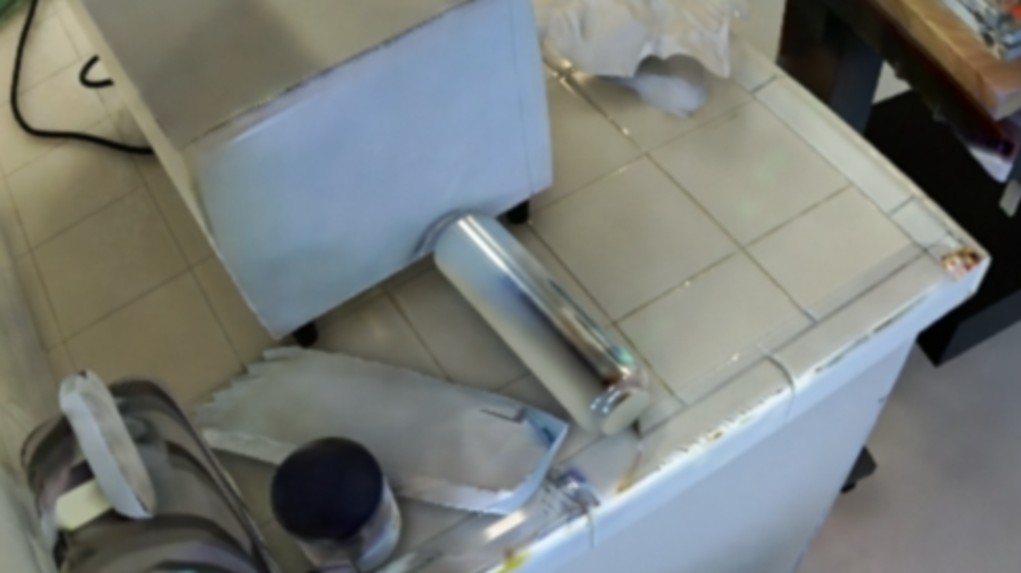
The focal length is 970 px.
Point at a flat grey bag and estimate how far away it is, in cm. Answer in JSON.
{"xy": [402, 419], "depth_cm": 58.2}
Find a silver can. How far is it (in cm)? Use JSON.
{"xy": [611, 383], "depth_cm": 54.3}
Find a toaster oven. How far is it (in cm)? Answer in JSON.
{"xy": [358, 82], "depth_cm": 50.5}
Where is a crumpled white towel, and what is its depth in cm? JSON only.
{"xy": [691, 7], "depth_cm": 71.2}
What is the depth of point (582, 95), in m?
0.729
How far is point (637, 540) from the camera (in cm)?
68.9
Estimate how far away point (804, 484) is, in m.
0.830
